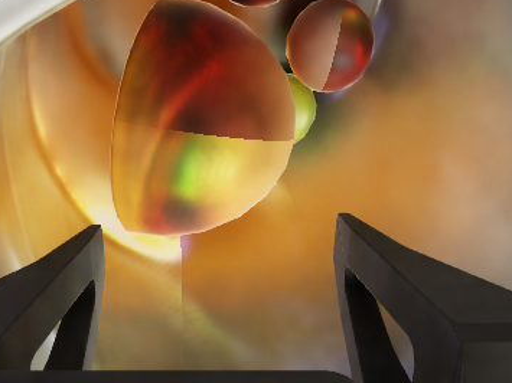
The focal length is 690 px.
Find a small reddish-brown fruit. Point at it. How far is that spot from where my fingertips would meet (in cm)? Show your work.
Where the fingertips would meet: at (219, 240), depth ≈ 17.4 cm
Small reddish-brown fruit: at (318, 41), depth ≈ 20.6 cm
Ahead = object depth - fingertip depth = 20.6 - 17.4 = 3.2 cm
Right of the fingertips ≈ 3.0 cm
Down from the fingertips ≈ -5.6 cm
Distance = √(ahead² + right² + down²) = √(3.2² + 3.0² + (-5.6)²) = 7.1 cm
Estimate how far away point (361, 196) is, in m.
0.23
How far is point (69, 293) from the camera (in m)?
0.14
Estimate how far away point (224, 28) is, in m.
0.19
